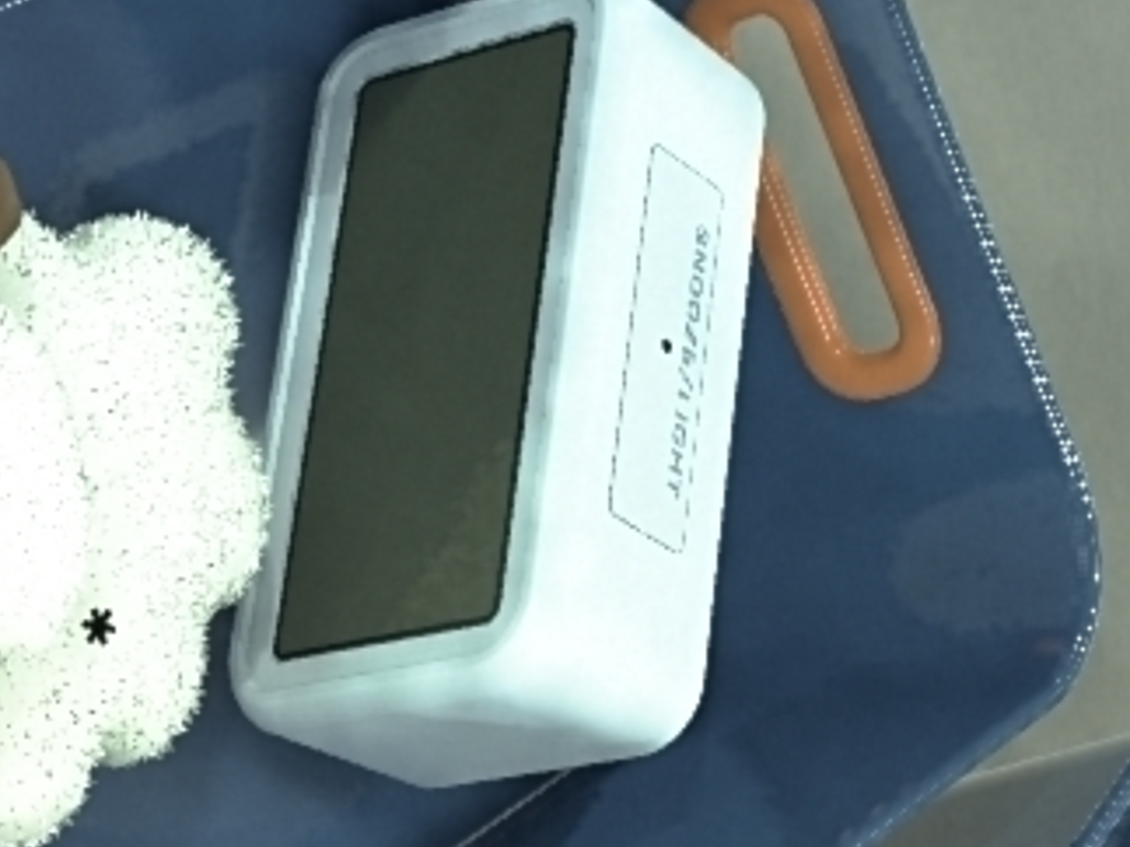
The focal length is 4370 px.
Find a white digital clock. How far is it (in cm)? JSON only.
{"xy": [512, 351], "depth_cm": 74.5}
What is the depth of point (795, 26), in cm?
80.6
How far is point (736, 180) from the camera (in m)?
0.781
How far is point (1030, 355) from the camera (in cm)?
80.8
